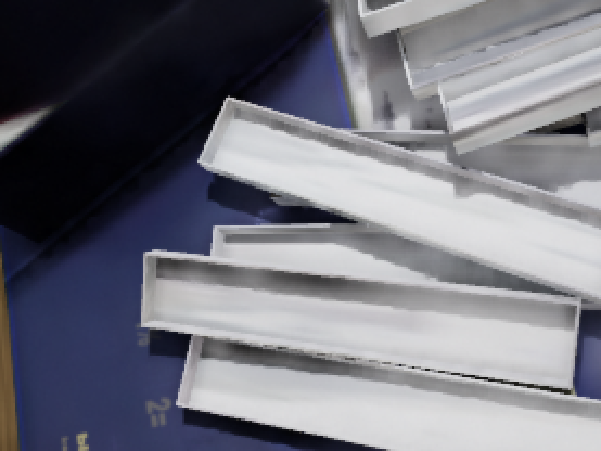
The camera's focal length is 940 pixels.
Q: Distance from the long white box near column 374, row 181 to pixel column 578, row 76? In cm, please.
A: 14.9 cm
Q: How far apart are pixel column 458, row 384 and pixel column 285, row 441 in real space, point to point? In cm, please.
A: 12.6 cm
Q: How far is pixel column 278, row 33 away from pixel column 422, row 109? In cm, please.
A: 12.9 cm
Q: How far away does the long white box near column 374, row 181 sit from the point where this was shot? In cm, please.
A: 66.2 cm
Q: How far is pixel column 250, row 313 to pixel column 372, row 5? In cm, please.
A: 23.0 cm
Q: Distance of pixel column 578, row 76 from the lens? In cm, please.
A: 60.8 cm
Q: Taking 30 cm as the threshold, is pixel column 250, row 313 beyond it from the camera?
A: yes
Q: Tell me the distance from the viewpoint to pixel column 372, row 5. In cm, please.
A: 64.8 cm
